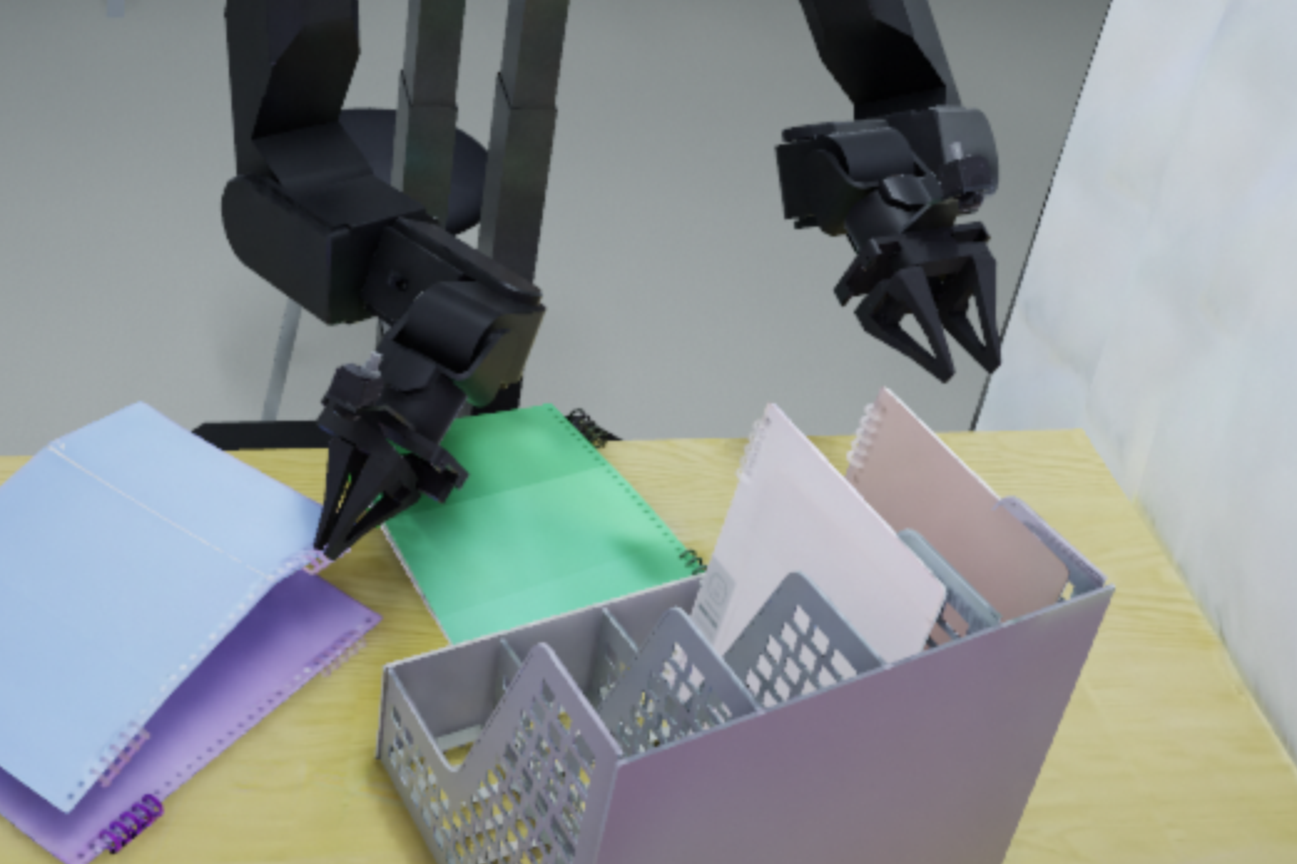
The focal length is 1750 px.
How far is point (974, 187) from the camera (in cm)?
117.2
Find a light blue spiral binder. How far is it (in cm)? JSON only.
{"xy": [95, 573], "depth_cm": 118.2}
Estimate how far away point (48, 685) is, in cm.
112.6
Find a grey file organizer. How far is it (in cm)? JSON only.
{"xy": [713, 820], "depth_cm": 91.4}
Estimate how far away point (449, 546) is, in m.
1.338
